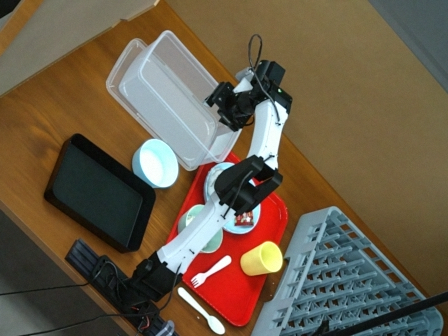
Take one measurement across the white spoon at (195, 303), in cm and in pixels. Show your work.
Actual span ≈ 16.0 cm
Edges: (180, 287), (223, 333)
Span in pixels = √((223 - 180)² + (333 - 287)²) = 63 px
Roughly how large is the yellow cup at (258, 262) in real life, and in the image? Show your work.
Actual span ≈ 10.3 cm
Edges: (243, 271), (280, 251)
Span in pixels = √((280 - 243)² + (271 - 251)²) = 42 px
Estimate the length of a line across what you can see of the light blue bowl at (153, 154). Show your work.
Actual span ≈ 12.0 cm
Edges: (138, 149), (176, 178)
Span in pixels = √((176 - 138)² + (178 - 149)²) = 48 px
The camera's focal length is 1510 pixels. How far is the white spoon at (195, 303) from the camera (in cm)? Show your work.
Depth = focal length · actual span / span in pixels = 1510 · 16.0 / 63 = 383.5 cm
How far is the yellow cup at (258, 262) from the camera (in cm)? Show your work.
Depth = focal length · actual span / span in pixels = 1510 · 10.3 / 42 = 370.3 cm
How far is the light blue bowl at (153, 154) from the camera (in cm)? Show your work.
Depth = focal length · actual span / span in pixels = 1510 · 12.0 / 48 = 377.5 cm
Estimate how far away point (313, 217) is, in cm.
392.0
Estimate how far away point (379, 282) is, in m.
4.061
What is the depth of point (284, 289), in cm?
376.5
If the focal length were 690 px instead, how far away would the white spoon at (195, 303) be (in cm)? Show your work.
Depth = focal length · actual span / span in pixels = 690 · 16.0 / 63 = 175.2 cm
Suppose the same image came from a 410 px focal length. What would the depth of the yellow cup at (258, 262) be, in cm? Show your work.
Depth = focal length · actual span / span in pixels = 410 · 10.3 / 42 = 100.5 cm
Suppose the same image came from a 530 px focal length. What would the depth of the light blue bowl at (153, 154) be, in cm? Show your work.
Depth = focal length · actual span / span in pixels = 530 · 12.0 / 48 = 132.5 cm
